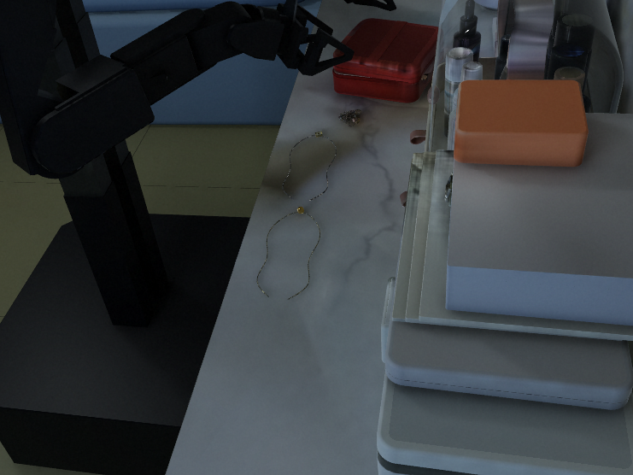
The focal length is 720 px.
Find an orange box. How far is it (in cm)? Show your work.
Location: (496, 120)
Edge pixels: (455, 123), (586, 123)
Span in pixels = 586 − 455 = 131 px
Real span ≈ 9.5 cm
Distance = focal length × real span ÷ span in pixels = 720 × 9.5 ÷ 131 = 52.2 cm
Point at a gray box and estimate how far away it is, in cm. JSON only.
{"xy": [499, 251], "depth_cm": 48.8}
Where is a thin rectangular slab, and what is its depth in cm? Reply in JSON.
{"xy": [438, 218], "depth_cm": 58.7}
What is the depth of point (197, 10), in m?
1.021
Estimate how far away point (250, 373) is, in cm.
75.5
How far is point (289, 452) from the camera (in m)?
0.678
